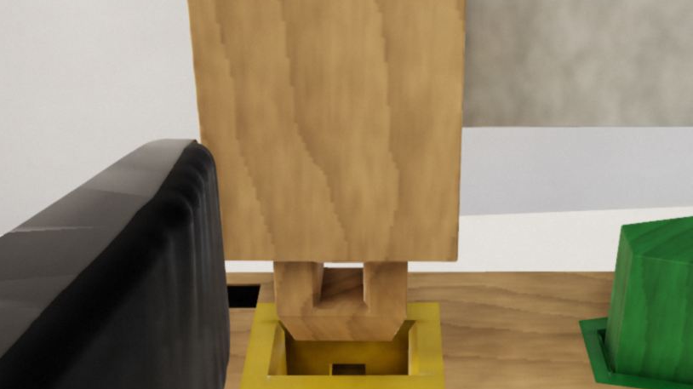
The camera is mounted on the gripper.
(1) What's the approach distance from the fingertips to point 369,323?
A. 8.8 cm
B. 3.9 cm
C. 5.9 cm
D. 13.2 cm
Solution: B. 3.9 cm
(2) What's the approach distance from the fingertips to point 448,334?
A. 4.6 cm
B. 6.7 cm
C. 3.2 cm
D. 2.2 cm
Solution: A. 4.6 cm
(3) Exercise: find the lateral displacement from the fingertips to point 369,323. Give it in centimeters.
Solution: Left 1.2 cm
